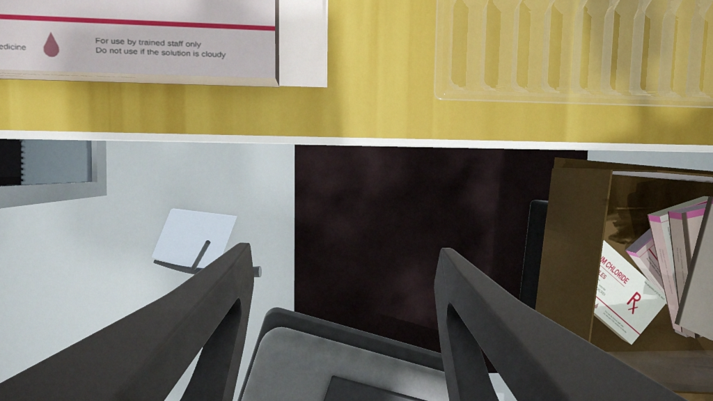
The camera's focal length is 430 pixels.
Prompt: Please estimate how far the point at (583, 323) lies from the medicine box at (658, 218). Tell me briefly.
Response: About 230 mm apart.

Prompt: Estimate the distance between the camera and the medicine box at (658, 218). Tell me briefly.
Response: I'd say 713 mm.

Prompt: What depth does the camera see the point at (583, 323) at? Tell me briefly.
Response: Approximately 655 mm.

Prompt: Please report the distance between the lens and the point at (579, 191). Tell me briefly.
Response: Somewhere near 687 mm.

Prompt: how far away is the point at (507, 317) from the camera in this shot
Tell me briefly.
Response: I'd say 74 mm.

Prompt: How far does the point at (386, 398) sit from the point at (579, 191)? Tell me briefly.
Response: roughly 487 mm

